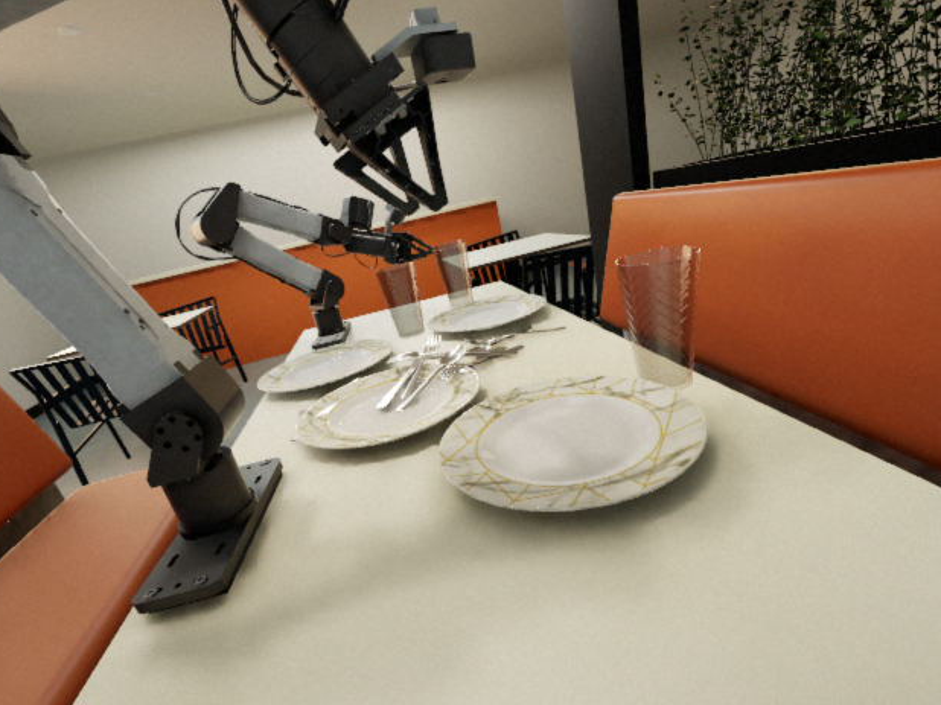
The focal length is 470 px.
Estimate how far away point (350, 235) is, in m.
1.102
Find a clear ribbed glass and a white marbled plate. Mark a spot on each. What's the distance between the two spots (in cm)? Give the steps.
Clear ribbed glass: at (661, 303), depth ≈ 48.0 cm
White marbled plate: at (521, 306), depth ≈ 100.5 cm
Offset in the image plane ≈ 11.0 cm
Depth offset = 100.5 − 48.0 = 52.5 cm
Total distance = √(offset in the image plane² + depth offset²) = √(11.0² + 52.5²) = 53.6 cm
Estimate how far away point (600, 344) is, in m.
0.717
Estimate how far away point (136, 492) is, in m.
1.313
